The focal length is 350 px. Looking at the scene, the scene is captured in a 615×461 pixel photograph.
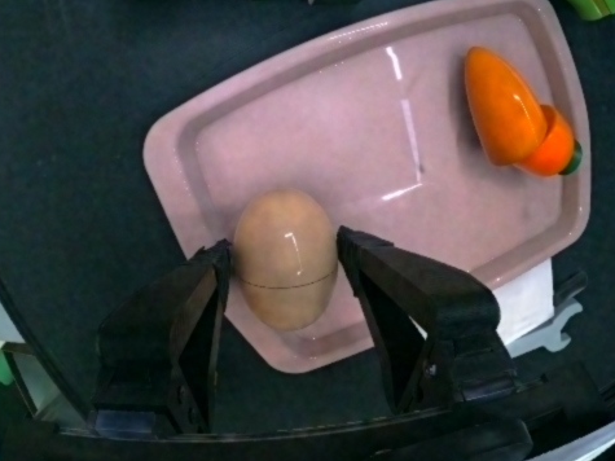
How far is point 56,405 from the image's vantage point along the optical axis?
0.427 m

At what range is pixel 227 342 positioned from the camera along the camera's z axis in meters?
0.184

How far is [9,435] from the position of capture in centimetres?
5.1

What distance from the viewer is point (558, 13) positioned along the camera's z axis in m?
0.137

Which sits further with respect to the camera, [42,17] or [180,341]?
[42,17]

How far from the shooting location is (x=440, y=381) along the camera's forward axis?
2.90 inches

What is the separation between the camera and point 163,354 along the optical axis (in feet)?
0.228

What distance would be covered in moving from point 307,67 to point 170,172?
71mm

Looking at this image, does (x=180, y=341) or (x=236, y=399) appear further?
(x=236, y=399)

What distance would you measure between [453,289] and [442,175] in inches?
3.66

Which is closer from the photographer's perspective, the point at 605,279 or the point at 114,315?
the point at 114,315

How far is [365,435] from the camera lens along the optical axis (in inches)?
2.38

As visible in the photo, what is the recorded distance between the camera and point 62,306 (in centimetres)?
16.3

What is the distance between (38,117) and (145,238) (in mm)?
84

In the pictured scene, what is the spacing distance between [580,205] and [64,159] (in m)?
0.281

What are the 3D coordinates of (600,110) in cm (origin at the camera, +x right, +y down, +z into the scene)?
(18.7, -7.9, 16.1)

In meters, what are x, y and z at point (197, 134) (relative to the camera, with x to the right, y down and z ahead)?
(-0.046, -0.042, 0.140)
